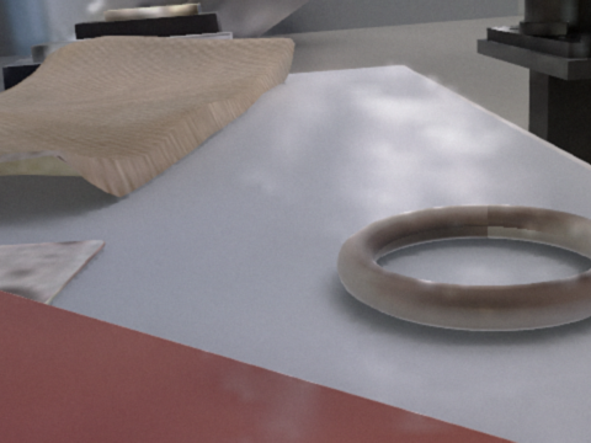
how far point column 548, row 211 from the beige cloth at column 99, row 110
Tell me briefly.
Close to 32.1cm.
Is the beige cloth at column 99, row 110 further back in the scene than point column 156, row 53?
no
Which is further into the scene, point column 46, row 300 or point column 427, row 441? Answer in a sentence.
Point column 46, row 300 is the more distant one.
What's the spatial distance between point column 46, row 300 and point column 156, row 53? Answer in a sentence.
It comes to 48.0cm.
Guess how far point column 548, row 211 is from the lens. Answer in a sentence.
I'd say 20.7cm.
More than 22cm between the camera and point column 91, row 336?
no
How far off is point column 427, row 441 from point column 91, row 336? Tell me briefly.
Roughly 6.9cm.
